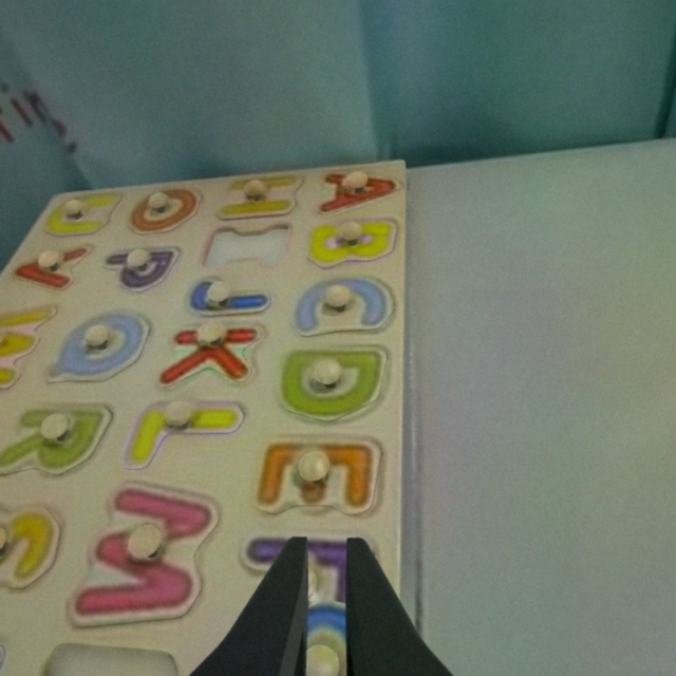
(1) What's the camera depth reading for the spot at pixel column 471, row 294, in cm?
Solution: 25.2
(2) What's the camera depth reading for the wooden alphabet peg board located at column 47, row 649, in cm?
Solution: 18.0
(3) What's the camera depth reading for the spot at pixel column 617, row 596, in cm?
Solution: 16.6
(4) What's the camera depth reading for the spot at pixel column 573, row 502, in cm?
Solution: 18.5
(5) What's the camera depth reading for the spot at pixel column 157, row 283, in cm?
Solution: 28.7
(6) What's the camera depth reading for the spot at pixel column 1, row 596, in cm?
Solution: 19.5
